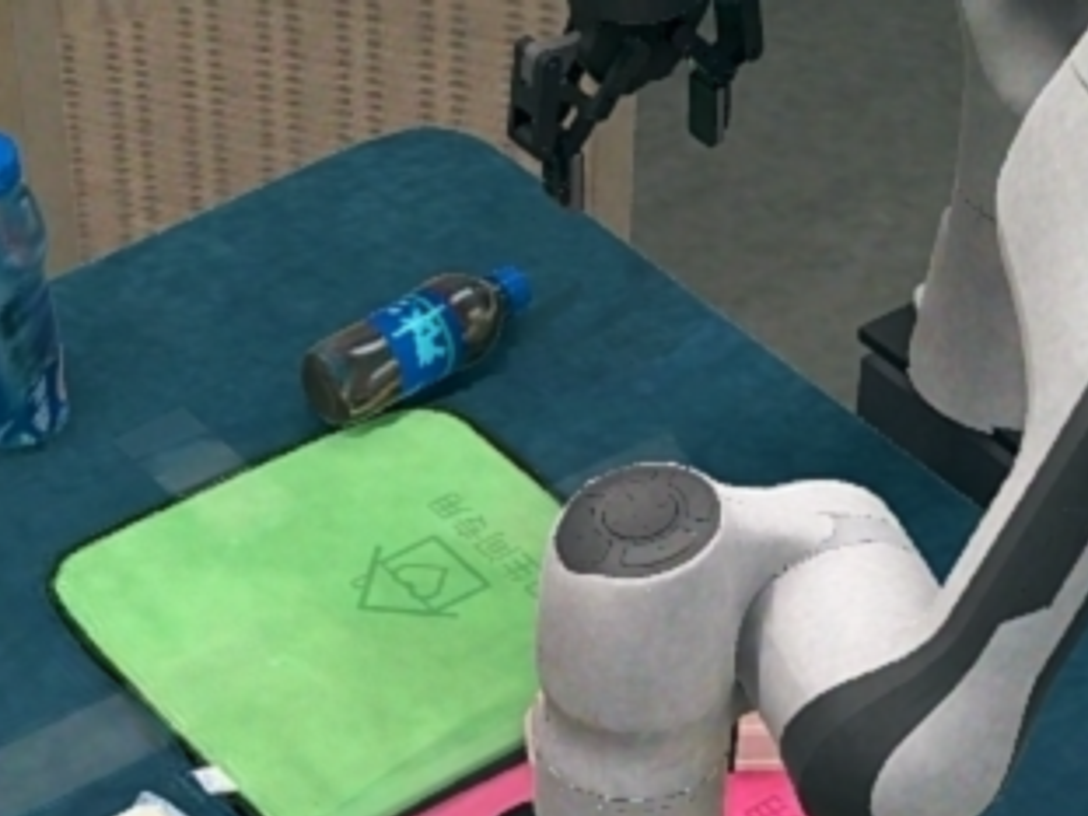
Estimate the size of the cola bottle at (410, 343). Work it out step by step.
Physical size ~ 14.7 cm
Opposite edges: (306, 395), (507, 295)
Size in the image = sqrt((507 - 306)**2 + (395 - 295)**2) = 225 px
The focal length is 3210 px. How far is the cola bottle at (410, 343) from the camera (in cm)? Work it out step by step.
Distance = focal length * physical size / size in the image = 3210 * 14.7 / 225 = 209.7 cm
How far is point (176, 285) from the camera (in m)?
2.102
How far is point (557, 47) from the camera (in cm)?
159.3
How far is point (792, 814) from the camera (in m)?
1.734
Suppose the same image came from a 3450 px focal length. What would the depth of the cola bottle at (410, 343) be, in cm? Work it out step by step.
Distance = focal length * physical size / size in the image = 3450 * 14.7 / 225 = 225.4 cm
